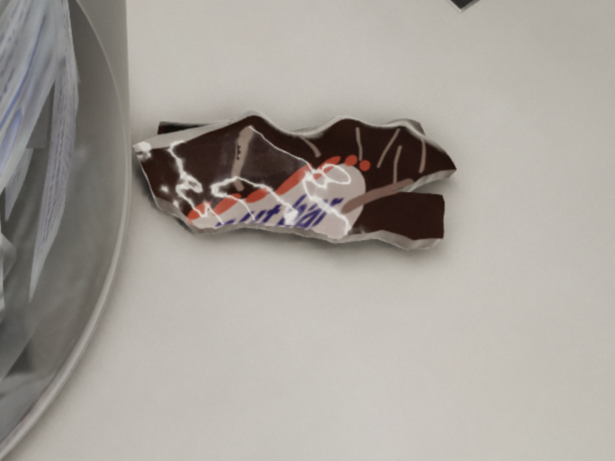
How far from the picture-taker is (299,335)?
1.142 feet

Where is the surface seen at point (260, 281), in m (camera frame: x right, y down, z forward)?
(-0.012, 0.014, 0.354)

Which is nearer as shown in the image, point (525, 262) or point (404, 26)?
point (525, 262)

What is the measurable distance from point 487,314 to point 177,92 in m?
0.11

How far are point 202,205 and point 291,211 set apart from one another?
2.4cm

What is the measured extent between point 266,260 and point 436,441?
66 mm

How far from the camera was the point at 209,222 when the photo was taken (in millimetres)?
350

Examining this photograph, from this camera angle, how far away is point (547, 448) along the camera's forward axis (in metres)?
0.34

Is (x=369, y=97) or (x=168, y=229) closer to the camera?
(x=168, y=229)

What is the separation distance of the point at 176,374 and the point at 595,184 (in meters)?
0.13

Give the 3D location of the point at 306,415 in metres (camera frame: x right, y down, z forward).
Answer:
(0.000, 0.047, 0.338)

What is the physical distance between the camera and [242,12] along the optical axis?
1.284 feet

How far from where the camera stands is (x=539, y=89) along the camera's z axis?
0.39 meters

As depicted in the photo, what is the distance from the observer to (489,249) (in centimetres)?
36.5

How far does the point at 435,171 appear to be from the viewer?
1.186ft

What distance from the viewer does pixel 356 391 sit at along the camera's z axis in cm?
34.3

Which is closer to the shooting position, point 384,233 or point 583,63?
point 384,233
